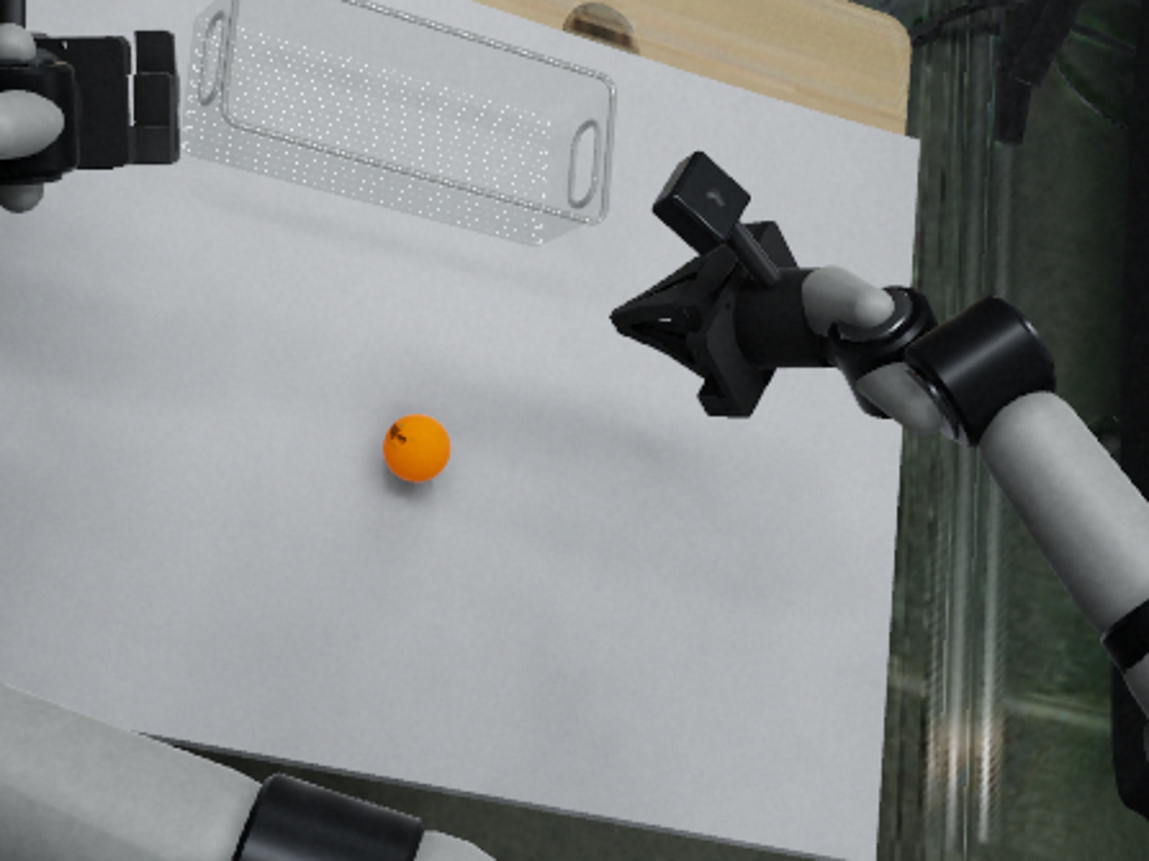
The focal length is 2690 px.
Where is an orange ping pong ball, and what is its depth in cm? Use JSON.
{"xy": [409, 443], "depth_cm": 158.9}
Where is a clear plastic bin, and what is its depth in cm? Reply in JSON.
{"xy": [440, 145], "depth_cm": 167.8}
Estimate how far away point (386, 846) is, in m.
0.973
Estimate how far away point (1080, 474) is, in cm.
136.9
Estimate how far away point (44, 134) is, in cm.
122.2
